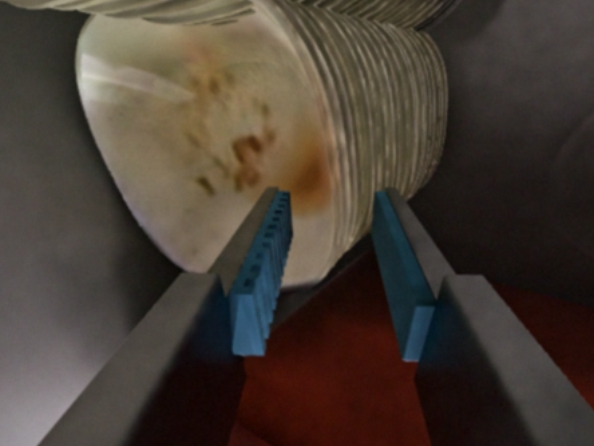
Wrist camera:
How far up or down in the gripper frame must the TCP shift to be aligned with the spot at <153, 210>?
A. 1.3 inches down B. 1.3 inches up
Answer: A
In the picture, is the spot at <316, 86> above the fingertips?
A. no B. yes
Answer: B
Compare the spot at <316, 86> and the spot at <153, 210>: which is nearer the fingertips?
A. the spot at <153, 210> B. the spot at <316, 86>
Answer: B
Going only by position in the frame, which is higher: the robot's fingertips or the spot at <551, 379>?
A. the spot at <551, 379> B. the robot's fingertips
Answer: B
